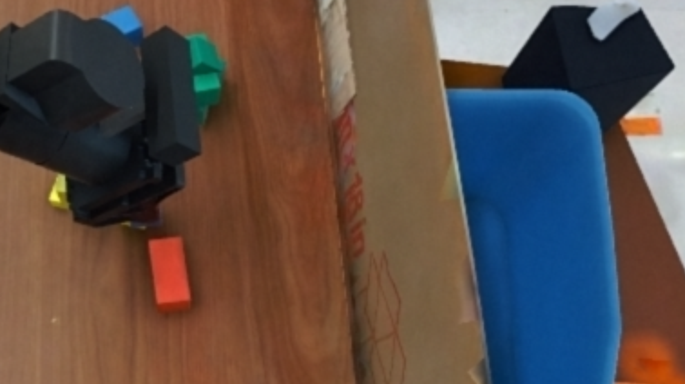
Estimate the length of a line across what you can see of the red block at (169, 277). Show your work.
Physical size: about 6.4 cm
Opposite edges: (165, 239), (174, 311)
Apparent size = sqrt((174 - 165)^2 + (311 - 239)^2) = 73 px
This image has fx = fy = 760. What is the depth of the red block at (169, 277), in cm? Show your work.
Distance from the camera = focal length * physical size / apparent size = 760 * 6.4 / 73 = 66.6 cm
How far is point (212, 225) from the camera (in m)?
0.711
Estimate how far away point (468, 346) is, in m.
0.543
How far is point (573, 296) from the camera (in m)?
0.759
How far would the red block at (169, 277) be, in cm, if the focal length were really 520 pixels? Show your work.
Distance from the camera = focal length * physical size / apparent size = 520 * 6.4 / 73 = 45.6 cm
